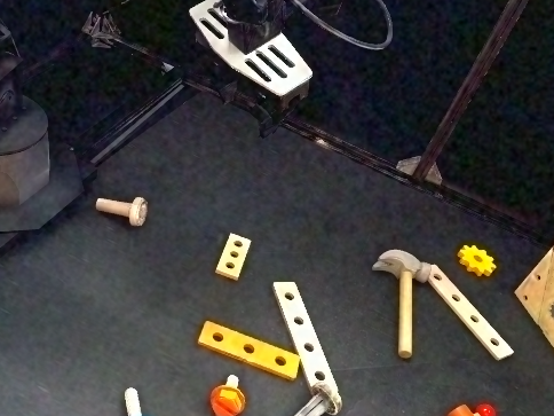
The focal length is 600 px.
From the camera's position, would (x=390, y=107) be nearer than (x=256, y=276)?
No

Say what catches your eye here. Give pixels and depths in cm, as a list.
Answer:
- long wooden strip [311,367]: 64.5 cm
- orange flat strip [264,352]: 64.0 cm
- wooden handled hammer [396,264]: 79.7 cm

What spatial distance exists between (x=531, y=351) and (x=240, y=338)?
1.272ft

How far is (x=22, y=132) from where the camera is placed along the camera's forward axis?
0.636 meters

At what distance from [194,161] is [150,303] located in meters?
0.277

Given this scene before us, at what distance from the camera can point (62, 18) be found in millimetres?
940

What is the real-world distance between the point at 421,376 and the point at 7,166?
1.681 feet

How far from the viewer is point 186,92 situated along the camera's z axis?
3.291 ft

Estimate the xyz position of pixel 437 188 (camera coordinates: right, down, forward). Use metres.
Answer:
(0.253, -0.030, 0.969)

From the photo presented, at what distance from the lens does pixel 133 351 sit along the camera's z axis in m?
0.599

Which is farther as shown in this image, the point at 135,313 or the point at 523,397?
the point at 523,397

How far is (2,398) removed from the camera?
20.50 inches

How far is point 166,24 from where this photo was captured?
39.64 inches

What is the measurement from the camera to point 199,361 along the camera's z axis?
614mm

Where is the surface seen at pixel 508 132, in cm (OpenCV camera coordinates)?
(33.9, -11.1, 90.9)

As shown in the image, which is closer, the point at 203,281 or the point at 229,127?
the point at 203,281

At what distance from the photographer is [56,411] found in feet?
1.728

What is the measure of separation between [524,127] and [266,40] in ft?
1.584
